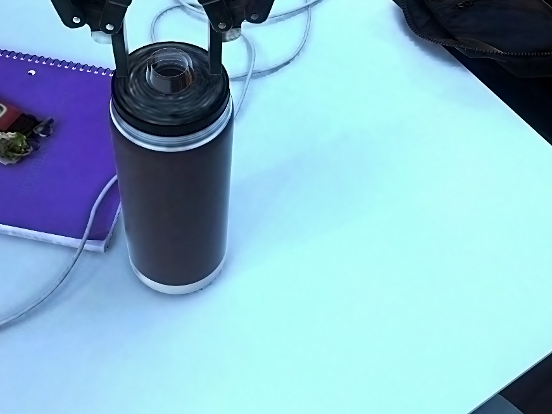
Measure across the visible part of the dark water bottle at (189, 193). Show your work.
Physical span ≈ 8.2 cm
Edges: (119, 195), (229, 192)
Span in the image = sqrt((229 - 119)^2 + (195 - 192)^2) = 110 px
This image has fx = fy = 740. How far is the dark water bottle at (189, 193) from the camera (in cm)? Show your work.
Depth = focal length * physical span / span in the image = 740 * 8.2 / 110 = 55.2 cm
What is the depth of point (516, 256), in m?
0.67
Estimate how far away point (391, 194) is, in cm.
70.7
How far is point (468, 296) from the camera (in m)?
0.65
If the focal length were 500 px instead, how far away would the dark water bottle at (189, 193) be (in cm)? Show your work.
Depth = focal length * physical span / span in the image = 500 * 8.2 / 110 = 37.3 cm
